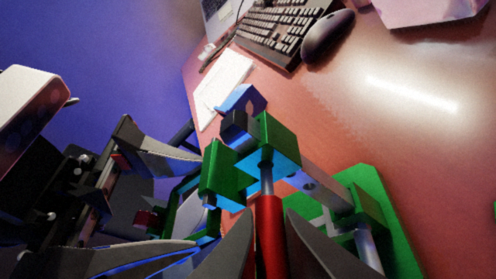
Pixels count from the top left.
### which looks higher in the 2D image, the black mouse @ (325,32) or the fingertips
The black mouse @ (325,32).

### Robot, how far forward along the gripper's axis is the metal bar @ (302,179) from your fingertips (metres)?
0.038m.

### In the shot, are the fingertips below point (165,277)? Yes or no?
No.

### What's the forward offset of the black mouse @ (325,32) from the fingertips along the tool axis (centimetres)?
30.8cm.

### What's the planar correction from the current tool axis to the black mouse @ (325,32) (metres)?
Right: 0.110m, up: 0.121m.

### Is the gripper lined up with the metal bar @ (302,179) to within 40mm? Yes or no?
Yes.

